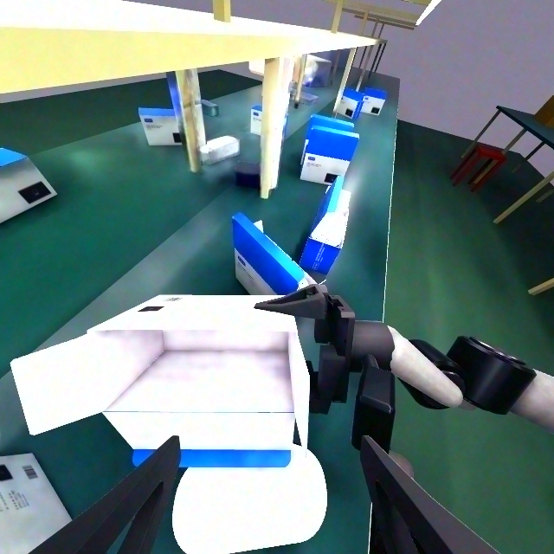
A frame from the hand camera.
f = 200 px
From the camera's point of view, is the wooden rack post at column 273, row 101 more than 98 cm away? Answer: no
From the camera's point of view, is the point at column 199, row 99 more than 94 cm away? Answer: no
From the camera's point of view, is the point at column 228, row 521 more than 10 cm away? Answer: yes
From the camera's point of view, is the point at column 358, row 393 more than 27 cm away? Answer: no
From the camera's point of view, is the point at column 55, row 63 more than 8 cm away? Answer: yes
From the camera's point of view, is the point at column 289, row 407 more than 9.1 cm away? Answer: yes
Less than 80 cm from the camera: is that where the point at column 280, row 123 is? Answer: yes
